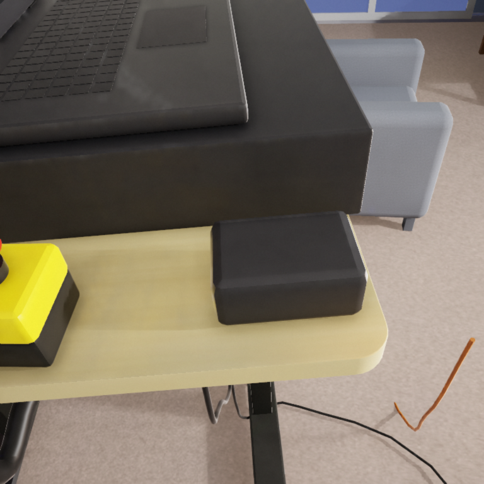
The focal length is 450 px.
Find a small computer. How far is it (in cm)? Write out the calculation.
Location: (298, 263)
Edge pixels: (210, 274), (362, 261)
Apparent size = sqrt((362 - 210)^2 + (274 - 261)^2) = 153 px
Physical size ≈ 10.2 cm
Distance from the camera = focal length * physical size / apparent size = 450 * 10.2 / 153 = 30.0 cm
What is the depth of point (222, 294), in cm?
29.1
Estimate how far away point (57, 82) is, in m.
0.40
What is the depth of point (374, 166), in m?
1.72
